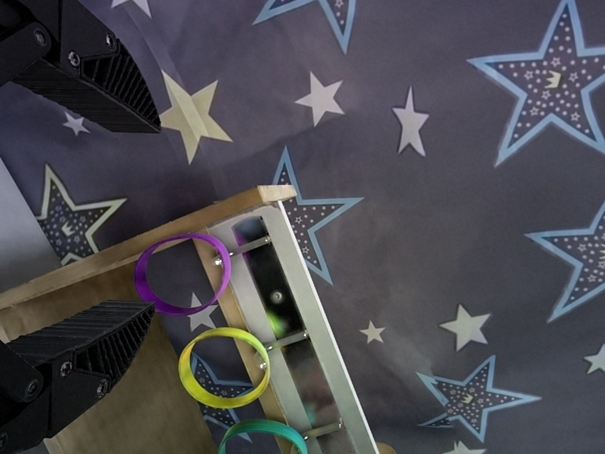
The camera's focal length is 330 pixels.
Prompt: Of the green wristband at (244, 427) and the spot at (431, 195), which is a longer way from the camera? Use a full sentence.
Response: Of the green wristband at (244, 427) and the spot at (431, 195), the one sitting further away is the spot at (431, 195).

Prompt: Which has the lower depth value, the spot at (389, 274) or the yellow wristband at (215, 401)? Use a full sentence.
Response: Checking the spot at (389, 274) against the yellow wristband at (215, 401), the one with less depth is the yellow wristband at (215, 401).

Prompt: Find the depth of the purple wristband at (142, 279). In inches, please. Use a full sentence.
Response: The distance between the lens and the purple wristband at (142, 279) is 10 inches.

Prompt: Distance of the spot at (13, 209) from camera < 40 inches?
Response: Yep.

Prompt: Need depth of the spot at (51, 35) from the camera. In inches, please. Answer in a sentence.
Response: The distance from the camera to the spot at (51, 35) comes out to 4 inches.

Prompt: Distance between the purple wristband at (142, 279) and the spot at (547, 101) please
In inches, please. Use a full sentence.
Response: The segment joining the purple wristband at (142, 279) and the spot at (547, 101) has a length of 19 inches.

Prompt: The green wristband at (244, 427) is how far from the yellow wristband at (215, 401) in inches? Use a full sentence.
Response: distance from the yellow wristband at (215, 401) to the green wristband at (244, 427) is roughly 1 inch

